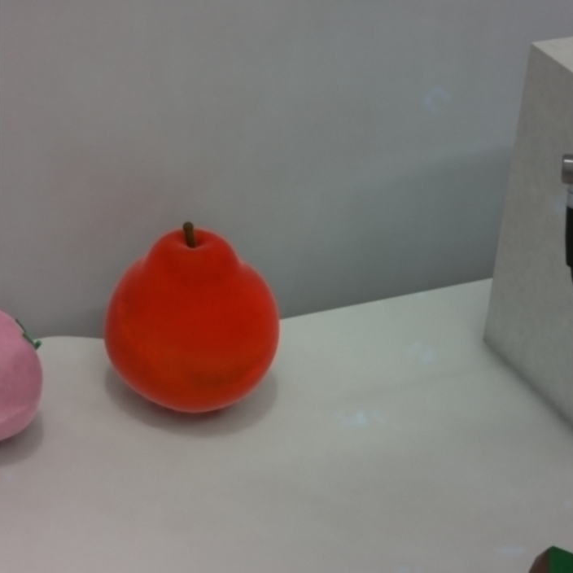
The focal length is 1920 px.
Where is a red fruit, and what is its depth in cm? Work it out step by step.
Pixel: (173, 315)
Opposite edges: (131, 265), (252, 389)
Size in pixels = √((252 − 131)² + (389 − 265)²) = 173 px
Real size ≈ 8.5 cm
Depth = focal length × real size ÷ size in pixels = 1920 × 8.5 ÷ 173 = 94.3 cm
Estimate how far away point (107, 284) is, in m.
1.00
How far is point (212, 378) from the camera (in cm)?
90.7
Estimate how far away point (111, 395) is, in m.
0.95
